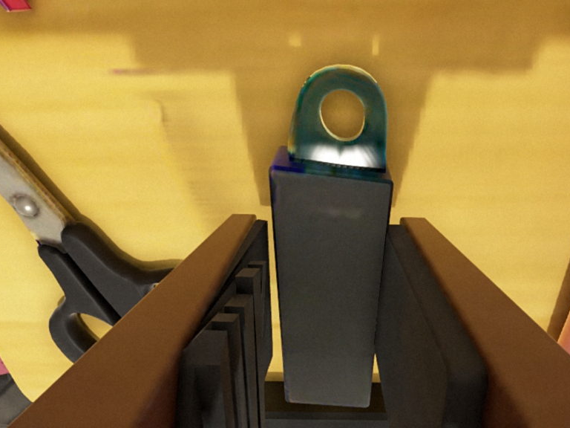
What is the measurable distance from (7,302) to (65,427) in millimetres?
121

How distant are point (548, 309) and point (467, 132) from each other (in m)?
0.062

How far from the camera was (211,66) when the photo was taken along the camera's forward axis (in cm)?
8.0

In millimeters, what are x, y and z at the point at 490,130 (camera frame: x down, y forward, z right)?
(-19, 80, 46)

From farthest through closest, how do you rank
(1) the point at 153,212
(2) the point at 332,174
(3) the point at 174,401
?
1. (1) the point at 153,212
2. (2) the point at 332,174
3. (3) the point at 174,401

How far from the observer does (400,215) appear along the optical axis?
0.092 m

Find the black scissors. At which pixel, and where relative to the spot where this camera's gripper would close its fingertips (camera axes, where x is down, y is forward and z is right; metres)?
(106, 286), offset (0.006, 0.039, -0.055)

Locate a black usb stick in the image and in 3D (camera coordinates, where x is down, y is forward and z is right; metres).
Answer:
(311, 197), at (-0.003, 0.056, 0.004)

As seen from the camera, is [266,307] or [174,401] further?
[266,307]

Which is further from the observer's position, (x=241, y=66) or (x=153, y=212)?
(x=153, y=212)

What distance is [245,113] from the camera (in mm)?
84

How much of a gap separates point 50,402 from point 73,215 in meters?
0.087

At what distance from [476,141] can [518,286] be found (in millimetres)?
46

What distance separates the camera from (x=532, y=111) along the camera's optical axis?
0.252ft

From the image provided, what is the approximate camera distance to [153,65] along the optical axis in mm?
81

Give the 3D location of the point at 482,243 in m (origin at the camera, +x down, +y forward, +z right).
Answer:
(0.008, 0.094, 0.052)

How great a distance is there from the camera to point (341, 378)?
75 mm

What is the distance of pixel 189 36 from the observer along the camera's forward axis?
3.06 inches

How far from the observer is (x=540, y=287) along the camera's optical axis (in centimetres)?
9.9
